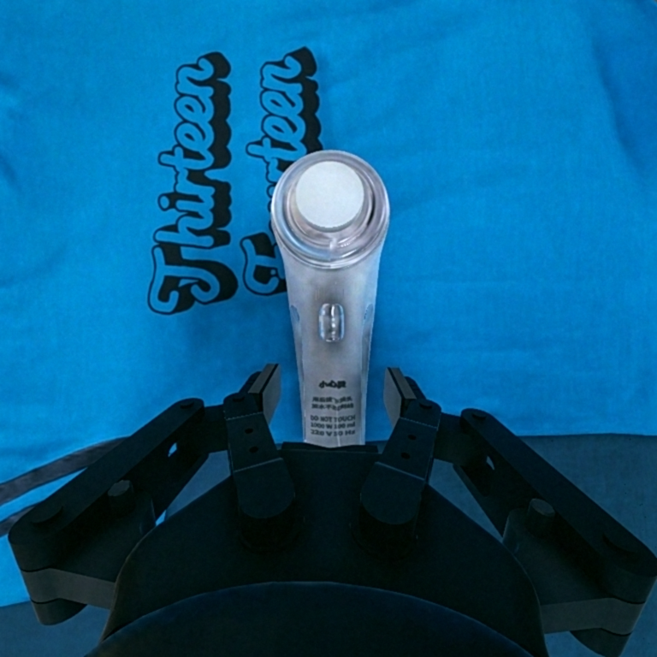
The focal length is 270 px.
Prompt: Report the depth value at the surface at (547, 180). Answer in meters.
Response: 0.209

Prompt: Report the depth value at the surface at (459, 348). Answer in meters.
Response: 0.215

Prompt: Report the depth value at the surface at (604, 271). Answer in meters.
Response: 0.212

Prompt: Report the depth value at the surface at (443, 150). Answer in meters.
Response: 0.214

